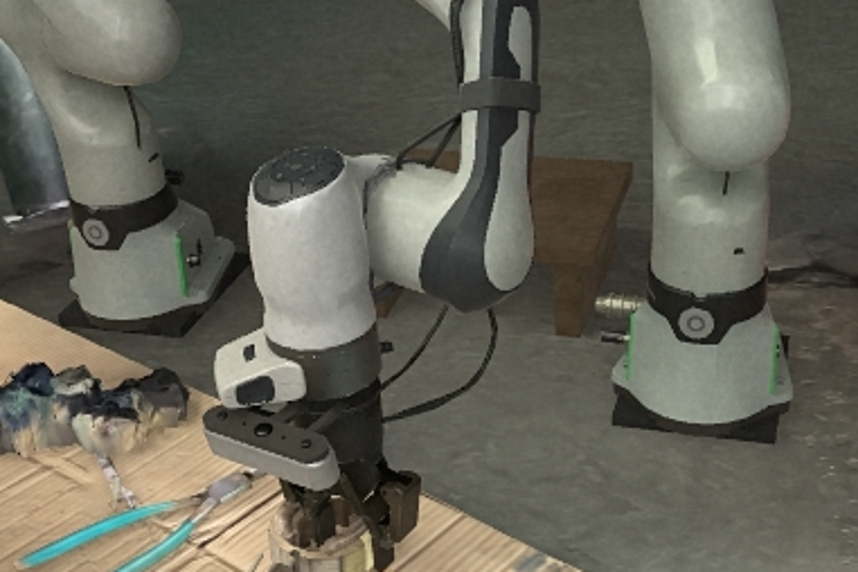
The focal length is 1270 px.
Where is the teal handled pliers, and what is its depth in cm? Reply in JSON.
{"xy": [233, 480], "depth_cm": 124.4}
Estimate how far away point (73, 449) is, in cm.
132.4
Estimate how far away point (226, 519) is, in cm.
120.7
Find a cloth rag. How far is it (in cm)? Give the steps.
Position in the image: (75, 406)
Edges: (85, 367), (85, 452)
Span in pixels = 452 - 367 = 85 px
True span ≈ 9.1 cm
Distance from the camera = focal length × true span / span in pixels = 1270 × 9.1 / 85 = 136.0 cm
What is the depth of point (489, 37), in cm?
90.9
